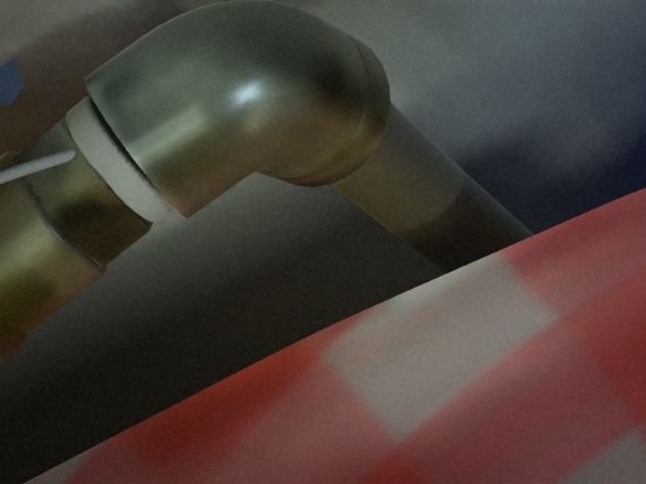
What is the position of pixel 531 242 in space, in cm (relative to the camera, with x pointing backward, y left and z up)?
(-39.5, -4.0, 0.0)

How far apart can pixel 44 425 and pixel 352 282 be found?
0.09 m

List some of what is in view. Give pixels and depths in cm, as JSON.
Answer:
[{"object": "brass valve", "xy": [190, 131], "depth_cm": 34.5}]

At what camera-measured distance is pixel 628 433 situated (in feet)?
1.30

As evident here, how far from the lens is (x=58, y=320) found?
19.95 inches

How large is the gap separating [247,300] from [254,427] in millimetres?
136

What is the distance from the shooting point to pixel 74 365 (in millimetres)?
538

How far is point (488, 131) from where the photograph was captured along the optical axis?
51.2 cm

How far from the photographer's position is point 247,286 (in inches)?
21.18

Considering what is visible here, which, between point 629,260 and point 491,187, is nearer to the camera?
point 629,260

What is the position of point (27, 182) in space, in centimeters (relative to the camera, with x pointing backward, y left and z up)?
(-35.2, 5.1, 1.0)

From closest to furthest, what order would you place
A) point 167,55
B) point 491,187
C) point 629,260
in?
point 167,55
point 629,260
point 491,187

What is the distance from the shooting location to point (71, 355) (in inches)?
20.89

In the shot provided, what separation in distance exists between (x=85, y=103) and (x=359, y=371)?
0.09 meters

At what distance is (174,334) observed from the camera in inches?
21.55

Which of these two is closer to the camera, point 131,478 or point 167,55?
point 167,55

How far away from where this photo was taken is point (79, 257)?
0.35 metres

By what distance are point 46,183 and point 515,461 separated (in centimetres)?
11.2
